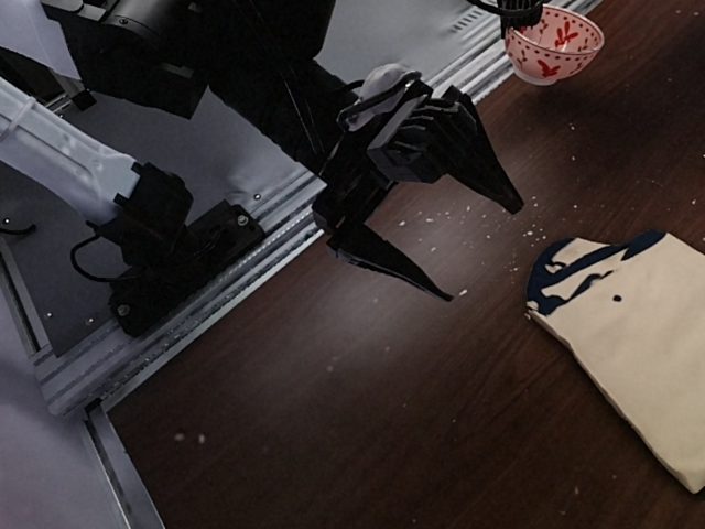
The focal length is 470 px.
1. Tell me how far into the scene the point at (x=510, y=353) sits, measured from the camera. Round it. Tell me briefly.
Maybe 18 in.
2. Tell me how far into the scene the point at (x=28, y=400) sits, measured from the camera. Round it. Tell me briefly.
Maybe 20 in.
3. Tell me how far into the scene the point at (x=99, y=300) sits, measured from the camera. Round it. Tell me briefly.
Maybe 23 in.
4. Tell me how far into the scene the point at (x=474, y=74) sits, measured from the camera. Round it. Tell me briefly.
Maybe 27 in.
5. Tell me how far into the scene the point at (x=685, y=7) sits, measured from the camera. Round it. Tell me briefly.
Maybe 26 in.
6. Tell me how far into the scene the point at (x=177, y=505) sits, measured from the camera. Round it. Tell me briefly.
Maybe 18 in.
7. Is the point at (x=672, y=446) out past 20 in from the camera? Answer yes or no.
No
